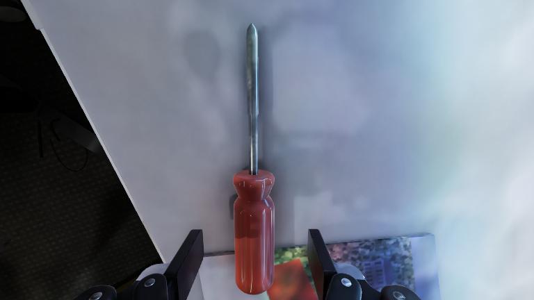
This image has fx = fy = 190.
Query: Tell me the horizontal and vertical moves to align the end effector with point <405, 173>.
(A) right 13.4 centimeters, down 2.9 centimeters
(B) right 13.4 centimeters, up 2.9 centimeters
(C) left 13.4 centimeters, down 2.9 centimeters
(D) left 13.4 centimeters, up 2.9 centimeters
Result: (B)
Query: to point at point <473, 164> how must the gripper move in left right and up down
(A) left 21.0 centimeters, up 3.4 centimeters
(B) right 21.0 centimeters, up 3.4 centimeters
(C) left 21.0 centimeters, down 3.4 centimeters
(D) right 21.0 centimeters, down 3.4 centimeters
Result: (B)
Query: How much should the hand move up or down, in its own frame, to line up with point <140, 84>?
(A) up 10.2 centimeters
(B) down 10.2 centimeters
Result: (A)
